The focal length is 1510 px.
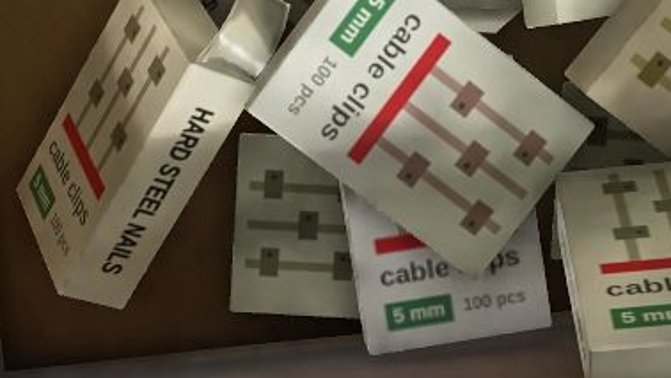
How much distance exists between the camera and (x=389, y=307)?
1.654ft

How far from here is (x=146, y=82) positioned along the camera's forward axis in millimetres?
474

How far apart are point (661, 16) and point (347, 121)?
0.325 feet

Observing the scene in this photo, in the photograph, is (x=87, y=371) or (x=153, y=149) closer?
(x=153, y=149)

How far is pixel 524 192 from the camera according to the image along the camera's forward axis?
478mm

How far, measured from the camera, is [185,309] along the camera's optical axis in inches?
21.70

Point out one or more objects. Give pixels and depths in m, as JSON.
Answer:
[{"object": "small carton", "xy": [409, 63], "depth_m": 0.466}]

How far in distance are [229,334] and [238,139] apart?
72 mm

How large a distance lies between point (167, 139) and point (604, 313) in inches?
5.72

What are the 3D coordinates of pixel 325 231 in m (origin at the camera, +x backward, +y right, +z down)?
(-0.526, -0.003, 0.015)

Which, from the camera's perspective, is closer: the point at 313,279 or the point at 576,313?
the point at 576,313

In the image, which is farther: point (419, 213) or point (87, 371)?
point (87, 371)

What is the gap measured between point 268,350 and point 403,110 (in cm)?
11.8

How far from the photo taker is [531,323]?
507 millimetres

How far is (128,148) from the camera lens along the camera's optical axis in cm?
47.2

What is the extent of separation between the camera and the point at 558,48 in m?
0.551

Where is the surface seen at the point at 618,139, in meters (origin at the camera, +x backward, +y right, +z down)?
(-0.524, 0.097, -0.017)

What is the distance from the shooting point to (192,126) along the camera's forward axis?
468 millimetres
